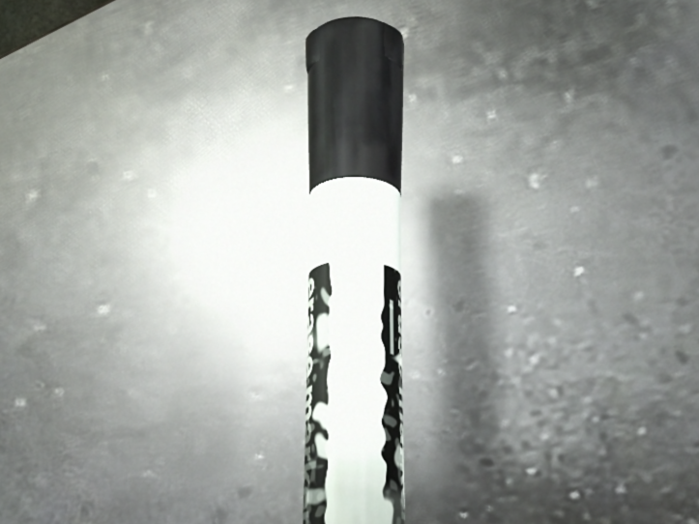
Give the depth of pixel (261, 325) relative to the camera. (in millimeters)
278
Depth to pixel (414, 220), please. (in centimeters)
27.7
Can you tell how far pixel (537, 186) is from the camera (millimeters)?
275
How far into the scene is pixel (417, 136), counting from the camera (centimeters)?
28.0
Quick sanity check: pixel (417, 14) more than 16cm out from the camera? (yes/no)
yes
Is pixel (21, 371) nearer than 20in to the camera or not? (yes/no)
yes
